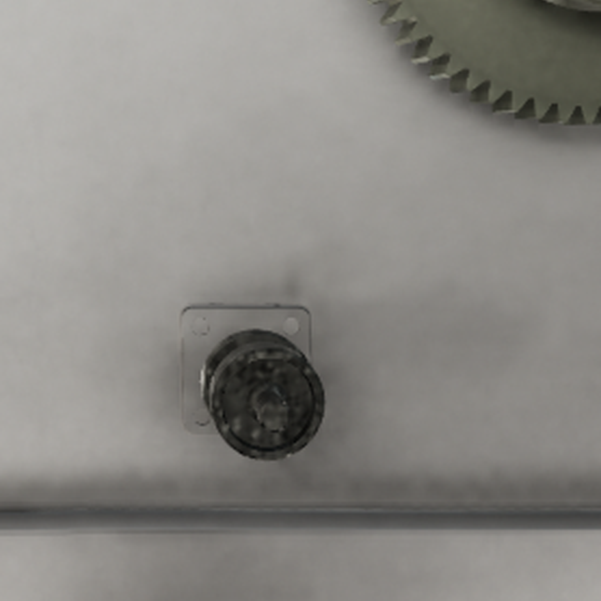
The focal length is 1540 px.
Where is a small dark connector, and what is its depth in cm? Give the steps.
Position in the image: (238, 372)
Edges: (216, 425), (308, 363)
Size in pixels = sqrt((308 - 216)**2 + (425 - 363)**2) = 111 px
Real size ~ 1.3 cm
Depth = focal length * real size / size in pixels = 1540 * 1.3 / 111 = 18.0 cm
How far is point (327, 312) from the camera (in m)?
0.209
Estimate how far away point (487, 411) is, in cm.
21.1
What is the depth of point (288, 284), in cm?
20.8
